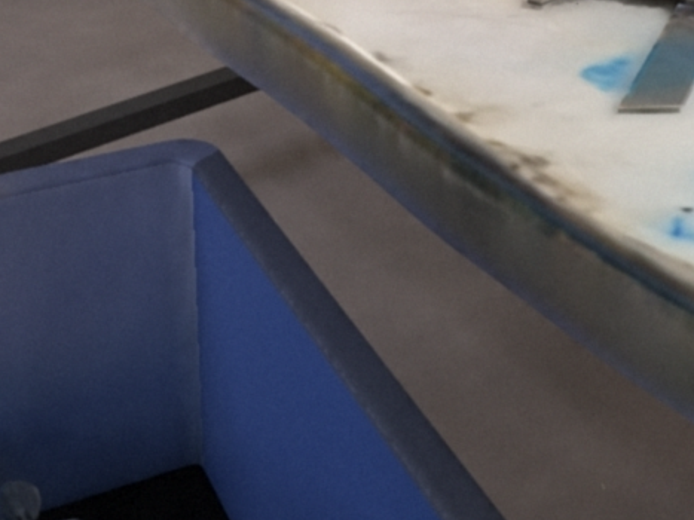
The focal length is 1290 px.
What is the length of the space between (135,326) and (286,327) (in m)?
0.157

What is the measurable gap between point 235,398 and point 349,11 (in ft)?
1.050

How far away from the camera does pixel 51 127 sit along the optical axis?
1554 mm

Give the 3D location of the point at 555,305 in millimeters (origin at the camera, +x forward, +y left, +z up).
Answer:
(334, -53, -11)

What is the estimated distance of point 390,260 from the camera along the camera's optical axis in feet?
5.173

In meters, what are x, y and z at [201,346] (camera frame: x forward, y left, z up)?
(0.723, 0.082, -0.049)

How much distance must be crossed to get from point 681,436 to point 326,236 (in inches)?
19.69

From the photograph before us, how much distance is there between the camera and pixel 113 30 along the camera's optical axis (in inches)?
81.76

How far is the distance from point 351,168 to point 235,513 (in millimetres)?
1058

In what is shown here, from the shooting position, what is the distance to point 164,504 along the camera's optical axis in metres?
0.745

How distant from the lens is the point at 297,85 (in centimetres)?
40.5

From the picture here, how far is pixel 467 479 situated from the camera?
0.487 metres

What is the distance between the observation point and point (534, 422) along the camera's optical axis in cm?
135.3

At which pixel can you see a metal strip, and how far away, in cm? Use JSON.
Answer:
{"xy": [684, 66], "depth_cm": 37.6}

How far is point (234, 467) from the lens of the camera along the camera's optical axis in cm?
70.9
